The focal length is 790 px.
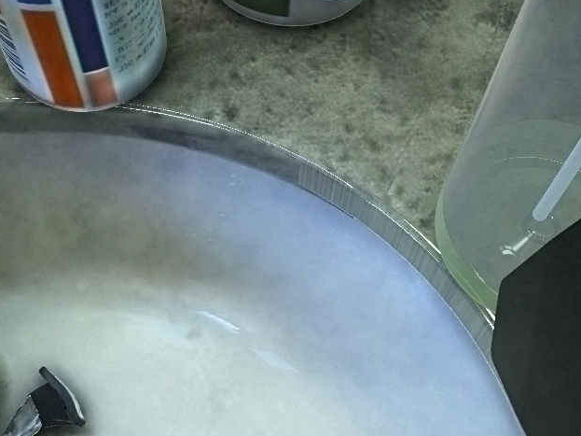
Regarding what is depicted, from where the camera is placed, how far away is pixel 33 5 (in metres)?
0.254

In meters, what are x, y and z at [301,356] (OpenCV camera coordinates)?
(0.005, 0.065, 0.372)

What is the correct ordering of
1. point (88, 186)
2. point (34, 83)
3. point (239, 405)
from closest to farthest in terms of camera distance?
point (34, 83)
point (88, 186)
point (239, 405)

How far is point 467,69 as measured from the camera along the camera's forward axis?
32.3 centimetres

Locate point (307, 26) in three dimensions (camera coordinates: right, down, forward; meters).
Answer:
(0.007, -0.080, 0.331)

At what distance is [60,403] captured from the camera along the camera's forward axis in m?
0.380

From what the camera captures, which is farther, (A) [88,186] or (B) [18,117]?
(A) [88,186]

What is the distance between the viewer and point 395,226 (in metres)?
0.286

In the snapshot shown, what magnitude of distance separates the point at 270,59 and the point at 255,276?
10.6 centimetres

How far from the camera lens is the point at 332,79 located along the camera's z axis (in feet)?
1.040

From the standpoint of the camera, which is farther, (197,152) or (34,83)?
(197,152)

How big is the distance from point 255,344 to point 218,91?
136 millimetres

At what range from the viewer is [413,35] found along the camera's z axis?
1.087 ft

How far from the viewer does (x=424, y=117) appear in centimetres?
30.9

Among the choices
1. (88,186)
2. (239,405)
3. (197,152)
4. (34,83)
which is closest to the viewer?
(34,83)

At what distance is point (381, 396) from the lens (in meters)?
0.338

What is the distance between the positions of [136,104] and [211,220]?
0.240 feet

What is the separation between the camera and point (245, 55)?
322 millimetres

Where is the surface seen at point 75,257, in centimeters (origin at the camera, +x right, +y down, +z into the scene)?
(-11.0, 2.0, 40.2)

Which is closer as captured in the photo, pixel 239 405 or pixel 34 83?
pixel 34 83

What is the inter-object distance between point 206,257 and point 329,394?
0.087 metres

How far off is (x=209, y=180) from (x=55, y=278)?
12.6 cm

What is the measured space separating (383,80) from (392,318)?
0.316 feet
